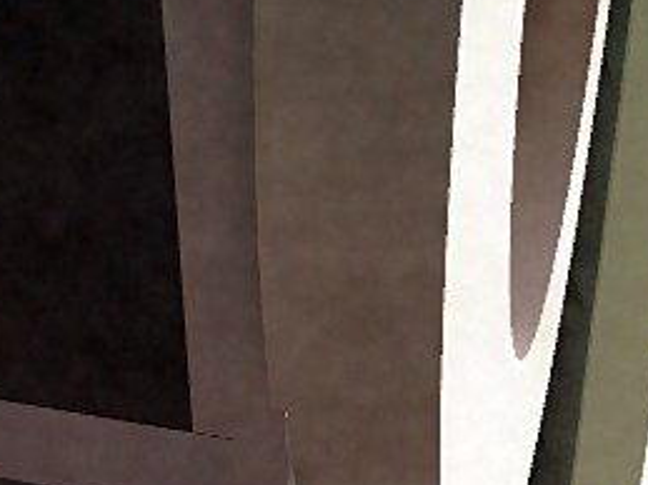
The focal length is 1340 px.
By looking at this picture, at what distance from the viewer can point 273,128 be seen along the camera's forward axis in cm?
19.0

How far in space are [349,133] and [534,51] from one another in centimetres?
31.1

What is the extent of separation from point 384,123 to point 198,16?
0.030m

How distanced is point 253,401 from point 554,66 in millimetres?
293

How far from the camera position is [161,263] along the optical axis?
0.902 feet

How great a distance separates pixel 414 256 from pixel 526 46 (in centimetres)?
30.7

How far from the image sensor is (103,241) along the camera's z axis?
0.929 feet

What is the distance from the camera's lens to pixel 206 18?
18.9 cm

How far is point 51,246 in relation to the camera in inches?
11.06

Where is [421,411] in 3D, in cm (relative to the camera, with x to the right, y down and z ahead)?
(1.5, 2.6, 20.9)

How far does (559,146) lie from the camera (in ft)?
1.541

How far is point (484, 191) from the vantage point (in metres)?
0.225

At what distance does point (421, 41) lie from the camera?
0.589 ft

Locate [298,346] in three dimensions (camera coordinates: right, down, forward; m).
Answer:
(-0.004, 0.016, 0.208)

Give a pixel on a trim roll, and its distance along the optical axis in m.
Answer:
(489, 101), 0.216 m
